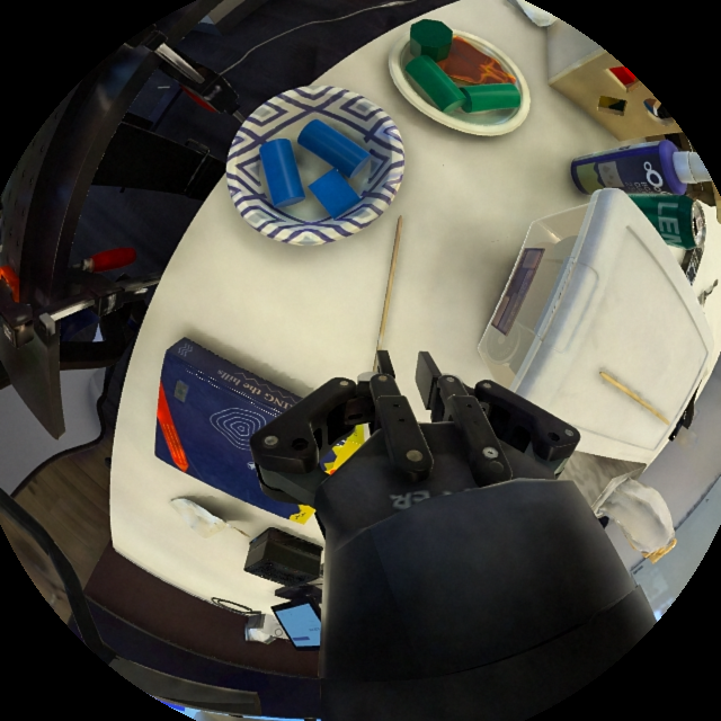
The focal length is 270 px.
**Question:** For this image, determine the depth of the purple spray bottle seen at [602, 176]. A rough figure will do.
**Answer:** 6 inches.

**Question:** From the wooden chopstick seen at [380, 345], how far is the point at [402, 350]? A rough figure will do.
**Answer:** 1 inch.

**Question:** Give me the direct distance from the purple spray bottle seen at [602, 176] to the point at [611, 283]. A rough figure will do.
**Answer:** 6 inches.

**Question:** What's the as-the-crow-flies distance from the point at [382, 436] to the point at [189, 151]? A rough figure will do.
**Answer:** 16 inches.

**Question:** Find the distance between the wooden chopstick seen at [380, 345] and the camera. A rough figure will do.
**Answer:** 11 inches.

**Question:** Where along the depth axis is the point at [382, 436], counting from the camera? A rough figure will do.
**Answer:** 4 inches.

